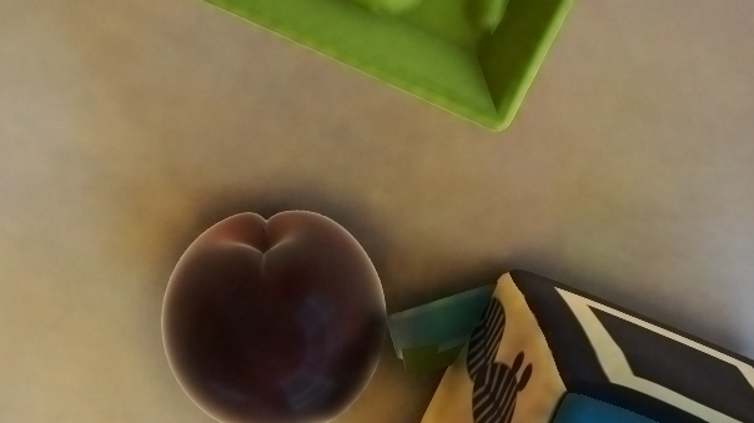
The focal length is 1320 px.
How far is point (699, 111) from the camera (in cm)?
32.9
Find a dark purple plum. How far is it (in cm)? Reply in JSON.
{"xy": [298, 322], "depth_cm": 29.3}
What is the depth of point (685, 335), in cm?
34.0
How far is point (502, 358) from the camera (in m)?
0.31
